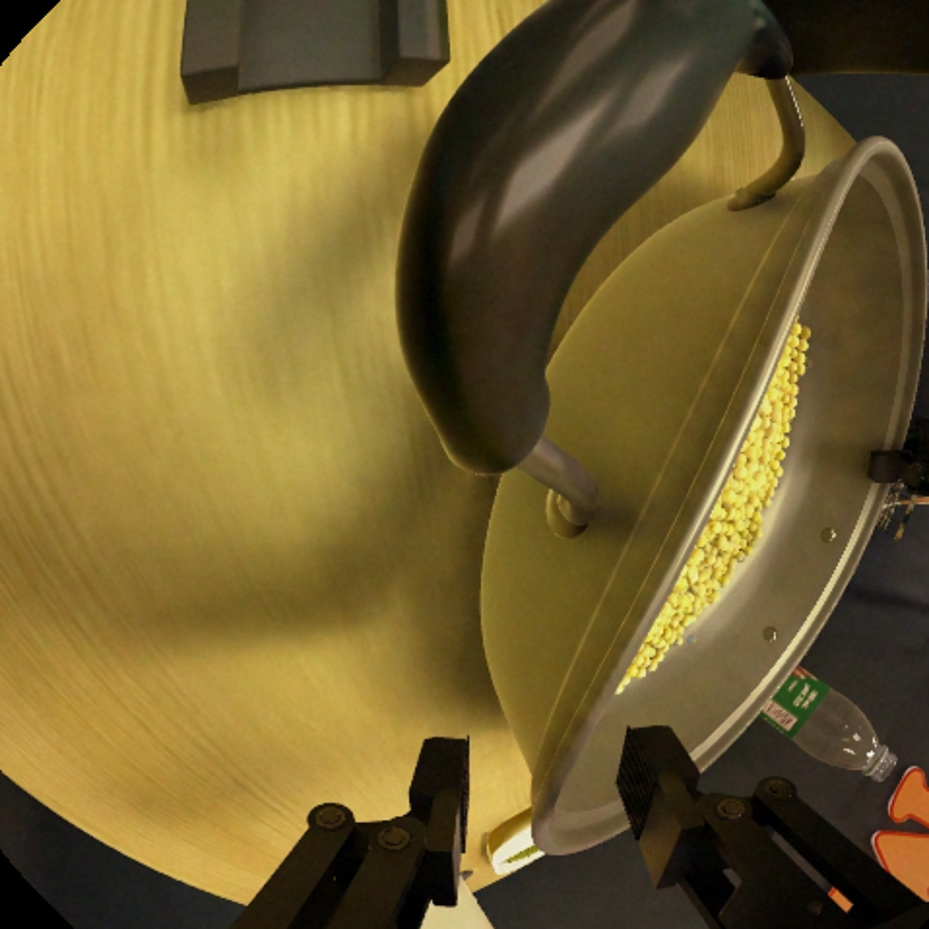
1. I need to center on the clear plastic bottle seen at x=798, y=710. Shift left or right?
right
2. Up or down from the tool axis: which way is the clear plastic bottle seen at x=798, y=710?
down
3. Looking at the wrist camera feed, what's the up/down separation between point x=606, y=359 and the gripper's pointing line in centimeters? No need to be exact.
up by 8
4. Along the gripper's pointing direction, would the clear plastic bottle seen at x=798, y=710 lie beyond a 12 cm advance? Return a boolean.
True
